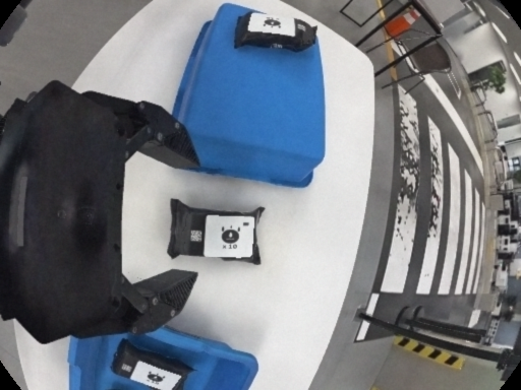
Prompt: Sideways and up-down adjustment to point the claw at the black packet at pixel [226, 228]?
Response: right 1.0cm, then down 1.0cm

Prompt: Sideways and up-down adjustment to point the claw at pixel [173, 80]?
Response: left 8.9cm, then up 22.0cm

Prompt: Sideways and up-down adjustment to point the claw at pixel [187, 362]?
Response: left 6.3cm, then down 23.2cm

